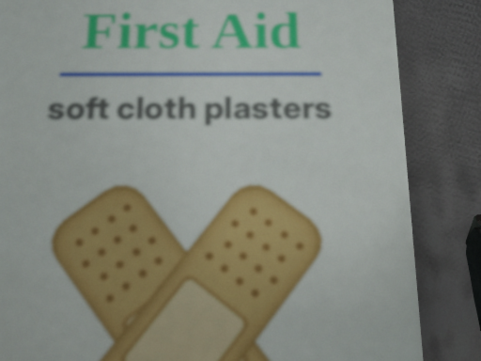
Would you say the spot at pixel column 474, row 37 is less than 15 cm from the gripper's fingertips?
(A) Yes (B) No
(A) Yes
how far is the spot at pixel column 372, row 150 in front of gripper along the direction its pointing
0.8 cm.
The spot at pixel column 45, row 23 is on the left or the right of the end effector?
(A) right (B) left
(B) left
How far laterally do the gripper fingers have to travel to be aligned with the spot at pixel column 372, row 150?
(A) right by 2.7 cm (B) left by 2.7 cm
(A) right by 2.7 cm
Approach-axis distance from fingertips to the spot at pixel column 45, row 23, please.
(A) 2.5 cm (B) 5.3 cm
(A) 2.5 cm
